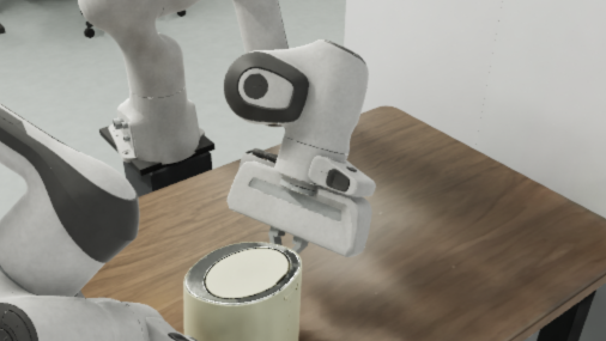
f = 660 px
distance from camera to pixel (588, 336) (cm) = 123
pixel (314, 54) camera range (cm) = 83
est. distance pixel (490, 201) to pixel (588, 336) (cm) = 34
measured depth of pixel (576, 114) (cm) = 110
